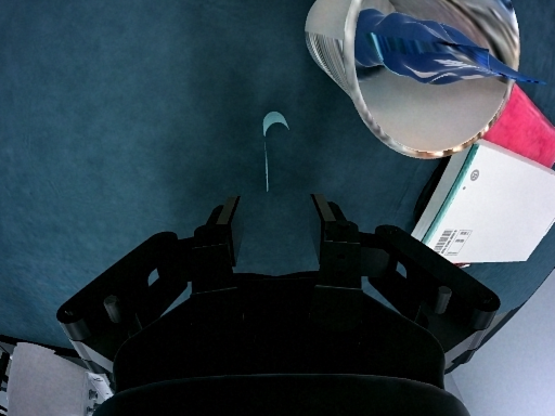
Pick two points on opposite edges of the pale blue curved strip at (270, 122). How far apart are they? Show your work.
Physical size ≈ 1.2 cm
Edges: (263, 125), (284, 118)
Size in the image = √((284 - 263)² + (125 - 118)²) = 22 px
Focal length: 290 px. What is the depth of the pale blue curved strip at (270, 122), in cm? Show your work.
Depth = focal length × physical size / size in the image = 290 × 1.2 / 22 = 15.8 cm
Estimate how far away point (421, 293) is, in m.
0.09
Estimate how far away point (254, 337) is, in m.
0.06
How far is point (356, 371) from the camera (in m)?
0.05
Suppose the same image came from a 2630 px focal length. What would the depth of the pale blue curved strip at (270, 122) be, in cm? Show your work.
Depth = focal length × physical size / size in the image = 2630 × 1.2 / 22 = 143.5 cm
